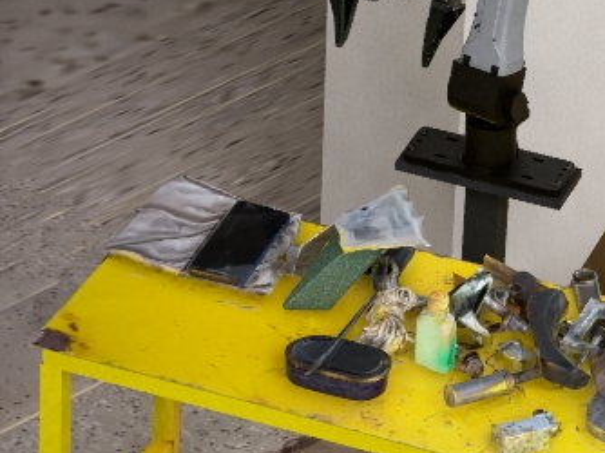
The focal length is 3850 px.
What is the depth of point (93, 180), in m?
5.43
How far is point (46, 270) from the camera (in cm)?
524.7
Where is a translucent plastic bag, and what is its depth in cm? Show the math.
Position in the image: (355, 229)
Opposite edges: (291, 290), (414, 212)
Apparent span = sqrt((414 - 291)**2 + (290 - 212)**2) = 146 px
True span ~ 16.5 cm
Depth = focal length * true span / apparent span = 3850 * 16.5 / 146 = 435.1 cm
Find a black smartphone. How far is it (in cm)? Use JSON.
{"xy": [230, 250], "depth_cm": 439.5}
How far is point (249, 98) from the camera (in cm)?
563.8
